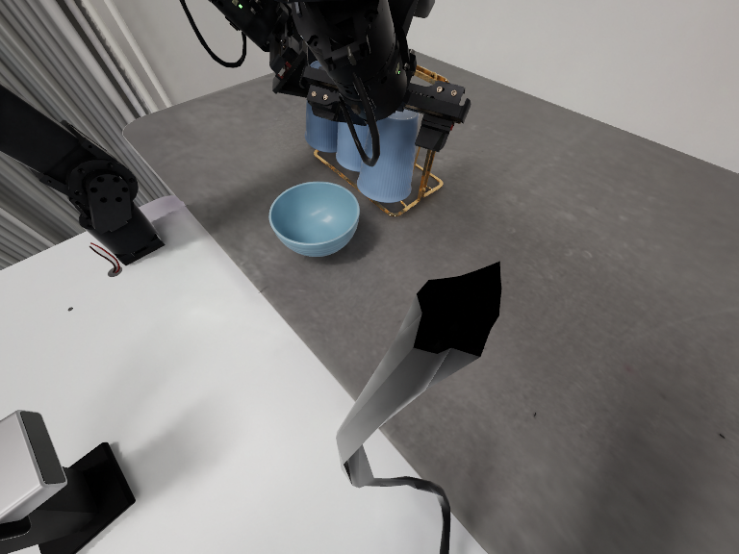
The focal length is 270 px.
<question>Does the blue bowl at column 310, row 226 lie beyond 20 centimeters of the camera? Answer in JSON.</question>
<answer>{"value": true}</answer>
<question>is the spot at pixel column 451, row 492 behind the spot at pixel column 405, row 227 depth-wise
Answer in JSON.</question>
<answer>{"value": false}</answer>
<question>What depth does the camera see the spot at pixel column 231, row 208 at? I need it in centimeters. A rough figure will do. Answer in JSON.</question>
<answer>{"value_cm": 45}</answer>
<question>In this picture, how far from the camera is the gold wire cup rack at column 425, row 171? I need it in centimeters. A rough figure will do. Answer in JSON.</question>
<answer>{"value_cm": 41}</answer>
